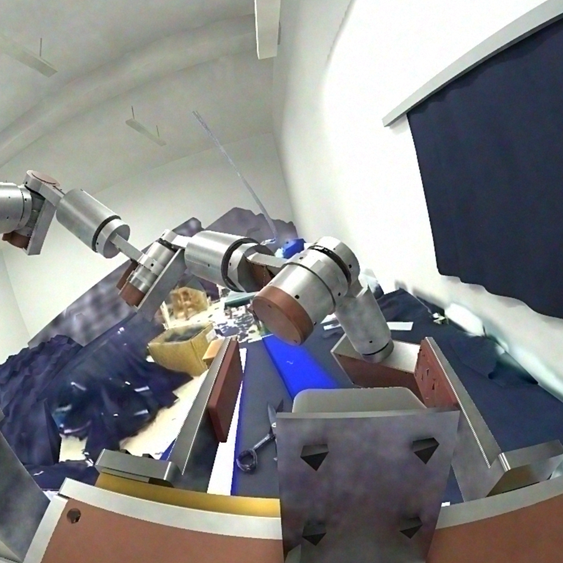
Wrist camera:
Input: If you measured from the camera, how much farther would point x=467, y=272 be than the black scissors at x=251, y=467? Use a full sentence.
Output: How much farther point x=467, y=272 is than the black scissors at x=251, y=467 from the camera: 16.5 cm.
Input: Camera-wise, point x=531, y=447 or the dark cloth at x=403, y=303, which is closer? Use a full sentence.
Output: Of the dark cloth at x=403, y=303 and point x=531, y=447, the one nearer the lens is point x=531, y=447.
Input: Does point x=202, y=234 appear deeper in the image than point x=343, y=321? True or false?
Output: True.
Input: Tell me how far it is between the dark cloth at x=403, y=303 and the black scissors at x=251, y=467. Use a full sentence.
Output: The distance from the dark cloth at x=403, y=303 to the black scissors at x=251, y=467 is 77.7 cm.
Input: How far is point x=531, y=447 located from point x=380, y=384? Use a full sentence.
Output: A straight line from point x=531, y=447 to point x=380, y=384 would be 35.9 cm long.
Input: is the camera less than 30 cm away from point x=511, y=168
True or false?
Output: False.
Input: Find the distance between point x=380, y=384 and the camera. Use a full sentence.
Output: From the look of it, point x=380, y=384 is 39.9 cm from the camera.
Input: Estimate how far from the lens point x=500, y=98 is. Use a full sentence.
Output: The distance from the camera to point x=500, y=98 is 38.4 cm.
